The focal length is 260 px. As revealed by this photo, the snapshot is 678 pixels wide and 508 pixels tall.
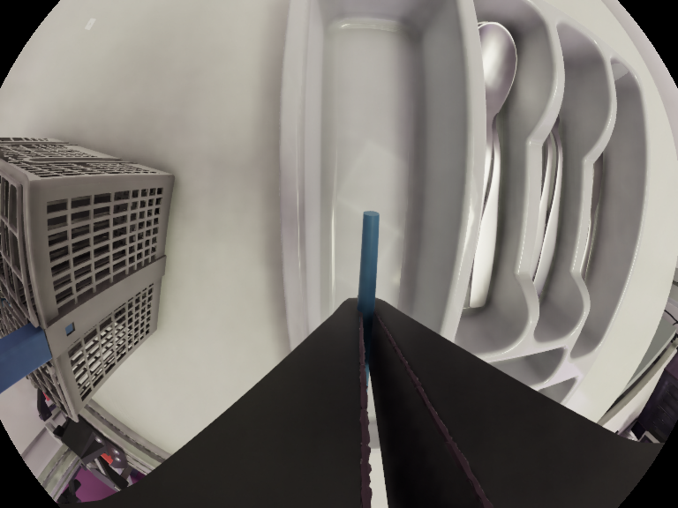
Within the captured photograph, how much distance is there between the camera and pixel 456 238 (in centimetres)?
11.5

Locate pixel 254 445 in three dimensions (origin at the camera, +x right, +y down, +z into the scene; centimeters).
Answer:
(-0.8, 1.8, 1.9)

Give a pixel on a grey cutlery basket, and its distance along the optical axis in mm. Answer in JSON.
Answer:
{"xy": [64, 295], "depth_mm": 86}

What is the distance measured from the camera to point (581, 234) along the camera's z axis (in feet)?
0.46

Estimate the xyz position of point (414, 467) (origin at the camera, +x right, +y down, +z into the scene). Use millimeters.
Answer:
(10, 30, 26)

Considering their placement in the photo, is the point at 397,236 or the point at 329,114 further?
the point at 397,236

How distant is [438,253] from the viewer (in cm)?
13.5

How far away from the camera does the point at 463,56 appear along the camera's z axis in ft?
0.29

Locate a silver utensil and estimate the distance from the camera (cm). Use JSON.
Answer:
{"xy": [481, 258], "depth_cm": 16.4}

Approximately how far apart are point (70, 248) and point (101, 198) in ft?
0.27

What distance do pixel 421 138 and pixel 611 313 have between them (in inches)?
9.26

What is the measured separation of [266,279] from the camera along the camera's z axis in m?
0.18

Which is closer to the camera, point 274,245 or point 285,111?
point 285,111

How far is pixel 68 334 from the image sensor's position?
73 mm

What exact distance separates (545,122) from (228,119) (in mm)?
203

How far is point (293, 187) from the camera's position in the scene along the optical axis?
0.10 m

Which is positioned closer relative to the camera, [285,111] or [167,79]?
[285,111]

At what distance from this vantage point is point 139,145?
0.15 meters

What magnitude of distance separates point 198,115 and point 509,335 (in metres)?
0.26
